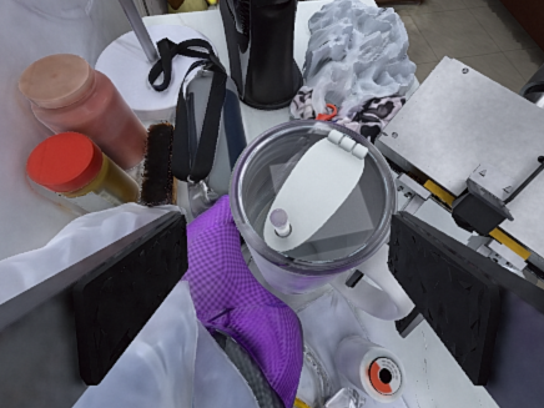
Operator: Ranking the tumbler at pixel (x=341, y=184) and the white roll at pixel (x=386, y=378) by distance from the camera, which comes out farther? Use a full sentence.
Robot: Between the white roll at pixel (x=386, y=378) and the tumbler at pixel (x=341, y=184), the one that lies farther from the camera is the white roll.
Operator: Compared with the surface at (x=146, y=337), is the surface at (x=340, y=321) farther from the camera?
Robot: Yes.
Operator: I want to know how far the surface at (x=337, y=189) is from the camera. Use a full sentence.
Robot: In this image, the depth of the surface at (x=337, y=189) is roughly 163 millimeters.
